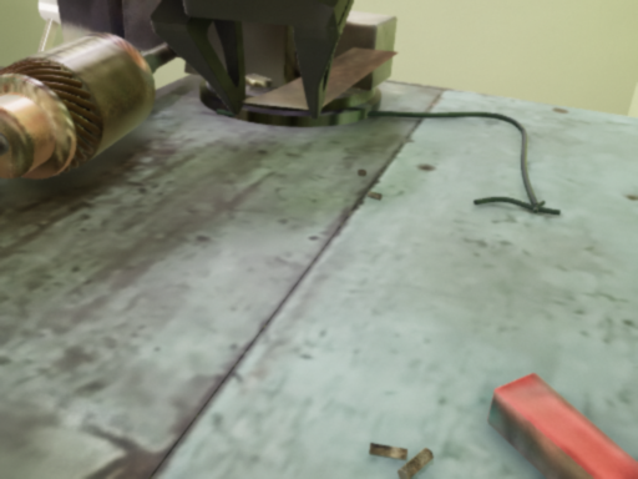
Q: Does the red block seen at x=552, y=418 lie beyond 9 centimeters of the camera? Return a boolean.
A: true
Q: Ranking the motor armature seen at x=40, y=126 and the dark cord seen at x=525, y=177 by distance from the camera, which comes out farther?
A: the dark cord
Q: Give me the depth of pixel x=62, y=129.
A: ~37 centimeters
Q: What is the distance between the camera and pixel x=342, y=81?
A: ~43 centimeters
Q: what is distance of pixel x=234, y=104 to the camera
A: ~36 centimeters
Q: Depth reading at pixel x=202, y=29?
A: ~31 centimeters
